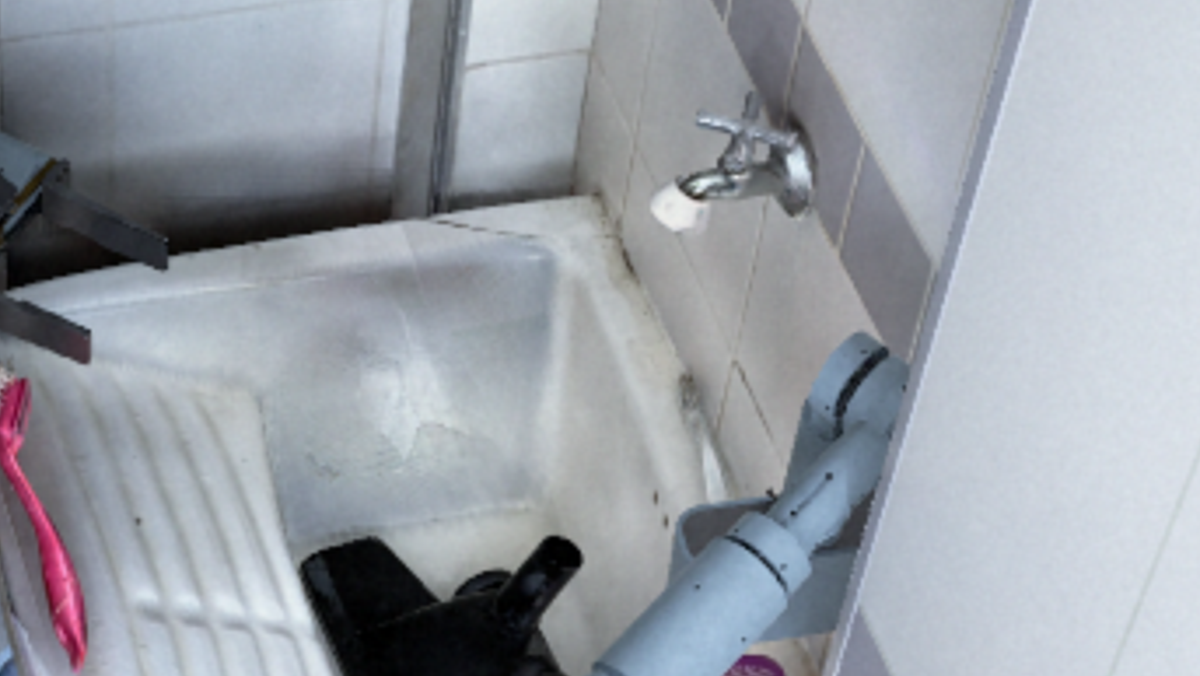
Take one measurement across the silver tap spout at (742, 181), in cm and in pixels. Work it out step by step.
True size ≈ 10.3 cm
Endpoints: (650, 194), (814, 172)
Size in pixels = √((814 − 650)² + (194 − 172)²) = 165 px
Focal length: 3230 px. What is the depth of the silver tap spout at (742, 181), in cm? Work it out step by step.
Distance = focal length × true size ÷ size in pixels = 3230 × 10.3 ÷ 165 = 201.6 cm
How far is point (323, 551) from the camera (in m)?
2.470
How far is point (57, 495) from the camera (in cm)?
218.3
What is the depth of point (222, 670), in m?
2.153
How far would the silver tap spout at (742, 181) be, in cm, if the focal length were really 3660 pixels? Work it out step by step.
Distance = focal length × true size ÷ size in pixels = 3660 × 10.3 ÷ 165 = 228.5 cm
